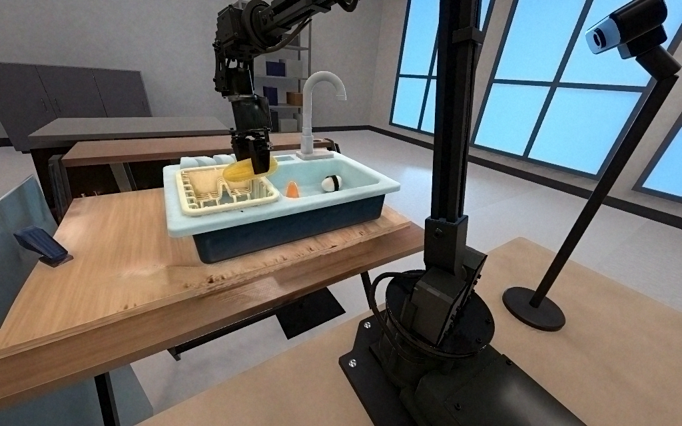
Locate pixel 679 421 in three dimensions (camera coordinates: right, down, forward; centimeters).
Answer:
(33.9, 20.9, 25.6)

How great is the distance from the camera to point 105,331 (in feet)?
0.942

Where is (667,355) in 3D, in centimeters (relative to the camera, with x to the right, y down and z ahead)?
(41.0, 18.0, 32.2)

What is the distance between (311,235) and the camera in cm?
45.2

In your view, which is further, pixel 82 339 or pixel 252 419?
pixel 82 339

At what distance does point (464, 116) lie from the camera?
177 mm

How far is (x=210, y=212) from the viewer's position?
0.344 meters

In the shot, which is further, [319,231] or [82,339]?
[319,231]

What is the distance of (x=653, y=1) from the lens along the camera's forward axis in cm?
19.5

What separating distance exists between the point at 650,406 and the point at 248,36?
0.584 m

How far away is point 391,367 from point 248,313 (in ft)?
0.616

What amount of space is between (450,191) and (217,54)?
345mm

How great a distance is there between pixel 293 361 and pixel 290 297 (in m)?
0.092

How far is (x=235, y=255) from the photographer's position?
0.387 metres

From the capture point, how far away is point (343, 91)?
0.557 metres

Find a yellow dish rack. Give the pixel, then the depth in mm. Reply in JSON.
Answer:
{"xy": [202, 185], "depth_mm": 468}

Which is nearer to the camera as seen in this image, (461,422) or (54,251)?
(461,422)

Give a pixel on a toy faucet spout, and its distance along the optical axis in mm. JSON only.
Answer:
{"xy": [311, 83], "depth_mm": 540}

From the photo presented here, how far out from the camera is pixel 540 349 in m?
0.318
